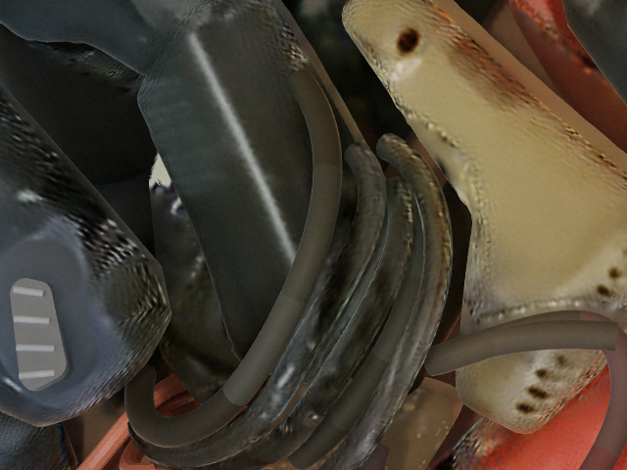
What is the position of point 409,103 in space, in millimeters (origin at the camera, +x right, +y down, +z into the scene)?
(28, -39, 644)

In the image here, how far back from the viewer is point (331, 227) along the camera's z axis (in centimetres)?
57.9

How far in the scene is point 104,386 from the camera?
2.028 feet

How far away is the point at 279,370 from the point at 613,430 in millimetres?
94

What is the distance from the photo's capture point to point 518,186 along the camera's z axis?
2.067 feet

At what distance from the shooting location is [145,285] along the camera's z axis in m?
0.609

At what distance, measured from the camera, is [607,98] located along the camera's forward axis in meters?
0.699

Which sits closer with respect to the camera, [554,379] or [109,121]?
[554,379]

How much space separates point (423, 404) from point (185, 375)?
74 mm

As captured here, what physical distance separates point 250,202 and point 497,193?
75 mm

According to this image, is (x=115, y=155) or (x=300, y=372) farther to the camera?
(x=115, y=155)

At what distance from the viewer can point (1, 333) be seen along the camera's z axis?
59.7 cm

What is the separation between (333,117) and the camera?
1.965 feet

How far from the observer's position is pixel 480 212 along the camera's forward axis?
0.635 metres

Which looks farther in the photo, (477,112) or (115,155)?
(115,155)

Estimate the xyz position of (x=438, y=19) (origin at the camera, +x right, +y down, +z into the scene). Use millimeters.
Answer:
(37, -64, 654)

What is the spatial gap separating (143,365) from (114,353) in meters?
0.027
